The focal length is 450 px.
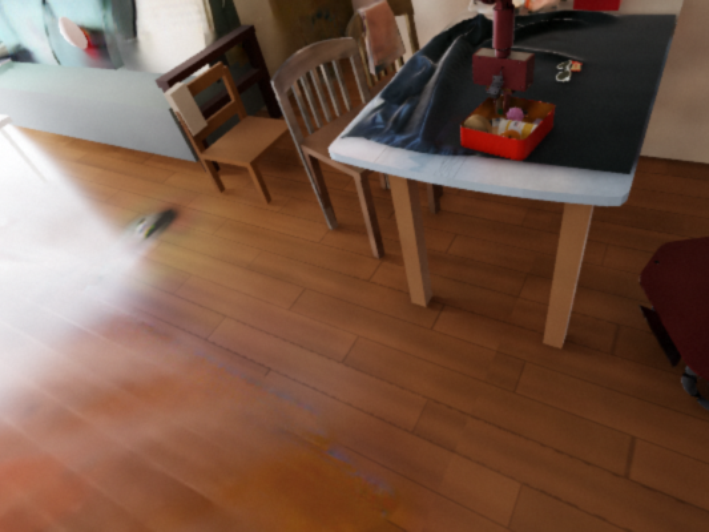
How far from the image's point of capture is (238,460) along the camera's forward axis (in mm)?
1453

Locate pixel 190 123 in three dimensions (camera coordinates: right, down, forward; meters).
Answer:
(-0.803, -0.704, 2.268)

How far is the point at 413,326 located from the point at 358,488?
58.5 centimetres

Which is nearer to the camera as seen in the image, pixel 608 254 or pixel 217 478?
pixel 217 478

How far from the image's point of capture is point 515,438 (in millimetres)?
1316

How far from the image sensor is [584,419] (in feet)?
4.297

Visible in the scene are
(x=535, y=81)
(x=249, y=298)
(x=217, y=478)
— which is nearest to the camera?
(x=535, y=81)

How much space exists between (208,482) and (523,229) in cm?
149.7

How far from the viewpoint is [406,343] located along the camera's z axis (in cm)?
162.0

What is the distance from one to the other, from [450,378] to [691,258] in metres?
0.813

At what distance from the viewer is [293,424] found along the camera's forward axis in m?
1.498

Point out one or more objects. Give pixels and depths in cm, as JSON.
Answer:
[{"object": "chair", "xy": [309, 152], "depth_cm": 183.4}, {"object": "pink towel", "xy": [378, 48], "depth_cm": 199.0}]

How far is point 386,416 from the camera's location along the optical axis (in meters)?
1.447

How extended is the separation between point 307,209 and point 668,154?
1682mm

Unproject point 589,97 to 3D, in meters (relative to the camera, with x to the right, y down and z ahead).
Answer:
(0.628, -0.449, 1.190)

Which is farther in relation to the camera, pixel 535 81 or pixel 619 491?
pixel 535 81

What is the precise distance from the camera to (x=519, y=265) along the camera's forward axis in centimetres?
175.8

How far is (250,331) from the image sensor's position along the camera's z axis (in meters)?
1.812
